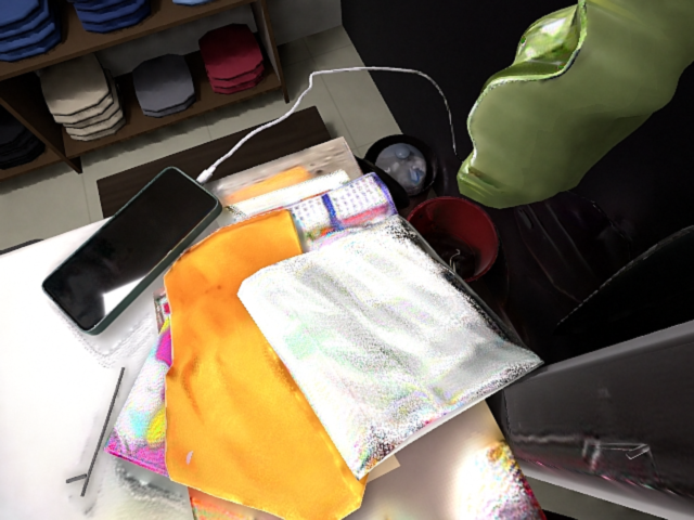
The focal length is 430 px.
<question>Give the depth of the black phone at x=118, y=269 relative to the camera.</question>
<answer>Approx. 39 centimetres</answer>
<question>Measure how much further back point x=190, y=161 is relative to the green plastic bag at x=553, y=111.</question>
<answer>Approx. 135 centimetres</answer>
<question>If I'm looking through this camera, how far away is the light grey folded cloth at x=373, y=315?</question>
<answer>Approx. 35 centimetres</answer>
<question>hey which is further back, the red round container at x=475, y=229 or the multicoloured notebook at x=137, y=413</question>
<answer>The red round container</answer>
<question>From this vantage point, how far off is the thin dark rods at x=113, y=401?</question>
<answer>Approx. 35 centimetres</answer>
